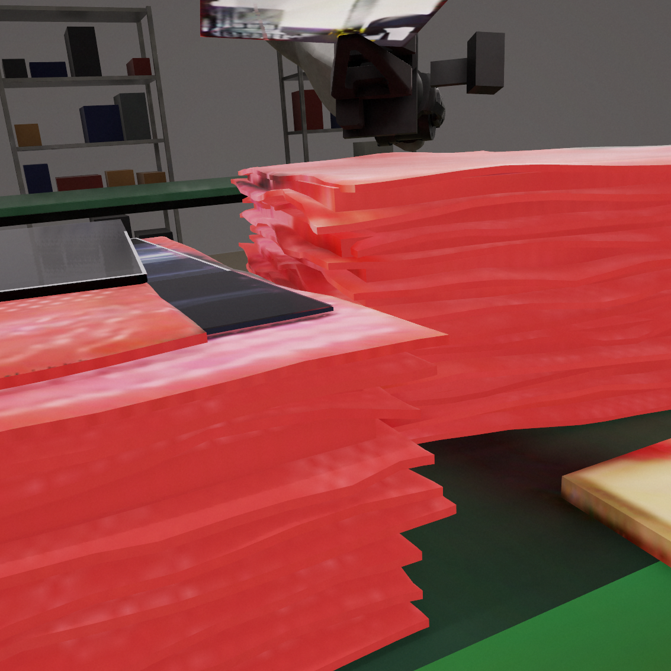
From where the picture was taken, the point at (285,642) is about one hundred seventy-eight millimetres away.
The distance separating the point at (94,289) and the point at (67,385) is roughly eighty-seven millimetres.
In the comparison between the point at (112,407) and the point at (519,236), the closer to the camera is the point at (112,407).
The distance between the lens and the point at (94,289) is two hundred thirty-eight millimetres.
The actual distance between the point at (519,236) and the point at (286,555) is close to one hundred eighty-three millimetres.
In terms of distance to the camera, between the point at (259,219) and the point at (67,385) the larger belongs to the point at (259,219).
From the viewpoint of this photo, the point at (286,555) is one hundred sixty-six millimetres away.
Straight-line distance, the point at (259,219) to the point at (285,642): two hundred ninety-four millimetres.
